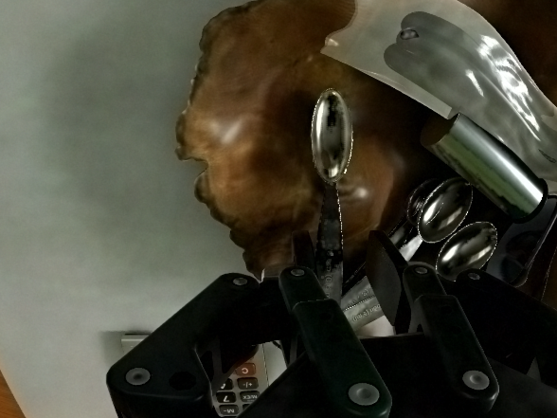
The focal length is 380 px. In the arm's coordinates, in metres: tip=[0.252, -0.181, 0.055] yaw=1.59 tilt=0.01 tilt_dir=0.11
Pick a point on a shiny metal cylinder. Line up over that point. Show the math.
Shiny metal cylinder: at (514, 200)
Spot straight below the gripper: (334, 243)
Error right in the image ≈ 0.103 m
Error up in the image ≈ 0.018 m
Image right, in the arm's axes = (cos(yaw), sin(yaw)) = (cos(1.59), sin(1.59)) = (-0.019, 1.000)
Image up, in the arm's axes = (-sin(yaw), cos(yaw)) = (-1.000, -0.019)
Move = error right * image right + error up * image up = 0.103 * (-0.019, 1.000) + 0.018 * (-1.000, -0.019) = (-0.020, 0.103) m
Target = tip + move = (0.252, -0.181) + (-0.020, 0.103) = (0.232, -0.078) m
Length of the move = sqrt((-0.020)^2 + 0.103^2) = 0.105 m
Lined up before the move (within 0.02 m)? 0.105 >= 0.02, so no
